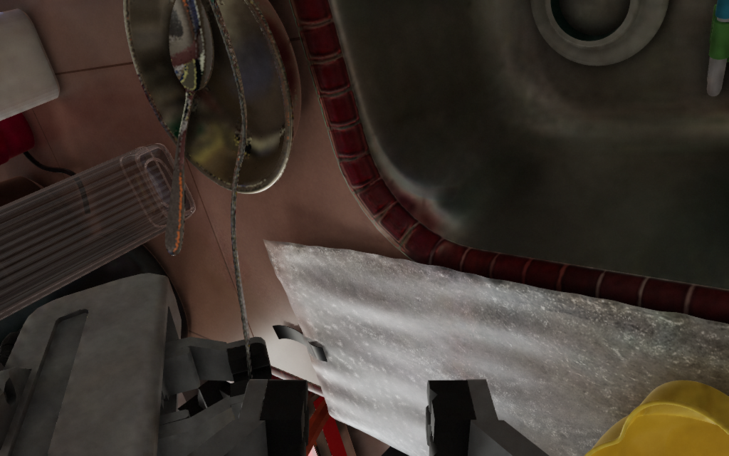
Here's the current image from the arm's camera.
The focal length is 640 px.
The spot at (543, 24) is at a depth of 17 inches.
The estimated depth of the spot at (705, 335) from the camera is 11 inches.
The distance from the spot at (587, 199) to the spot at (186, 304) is 18 inches.
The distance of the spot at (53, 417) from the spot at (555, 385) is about 10 inches.
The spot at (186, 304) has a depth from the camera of 27 inches.
